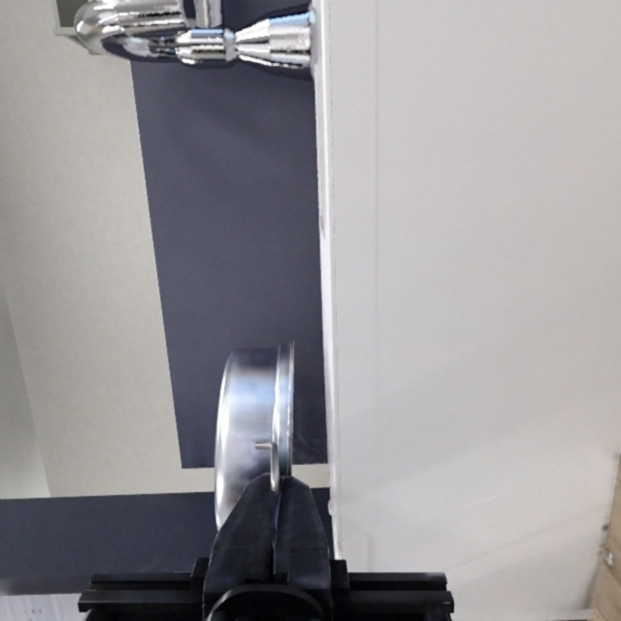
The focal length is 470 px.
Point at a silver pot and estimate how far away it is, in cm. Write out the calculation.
Location: (244, 393)
Opposite edges: (216, 433), (291, 434)
Size in pixels = sqrt((291 - 216)^2 + (434 - 433)^2) = 75 px
Physical size ≈ 3.1 cm
Distance from the camera = focal length * physical size / size in pixels = 470 * 3.1 / 75 = 19.4 cm
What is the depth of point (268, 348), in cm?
22.3
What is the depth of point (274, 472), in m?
0.17
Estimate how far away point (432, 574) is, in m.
0.13
